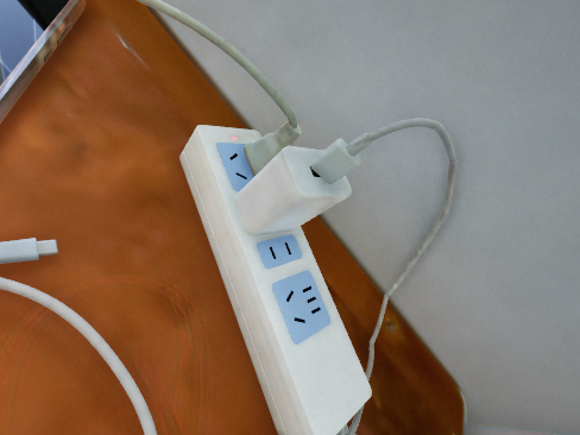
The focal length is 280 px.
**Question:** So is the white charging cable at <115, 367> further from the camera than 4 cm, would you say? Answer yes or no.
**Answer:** Yes.

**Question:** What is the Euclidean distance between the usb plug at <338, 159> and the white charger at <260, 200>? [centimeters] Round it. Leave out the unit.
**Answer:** 4

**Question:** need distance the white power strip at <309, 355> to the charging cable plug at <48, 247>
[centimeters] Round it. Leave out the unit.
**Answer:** 14

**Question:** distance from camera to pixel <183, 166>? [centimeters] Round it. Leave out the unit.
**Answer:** 18

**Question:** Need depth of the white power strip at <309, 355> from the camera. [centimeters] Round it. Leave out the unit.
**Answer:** 14

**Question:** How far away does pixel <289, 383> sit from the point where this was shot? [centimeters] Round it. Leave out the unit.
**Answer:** 13

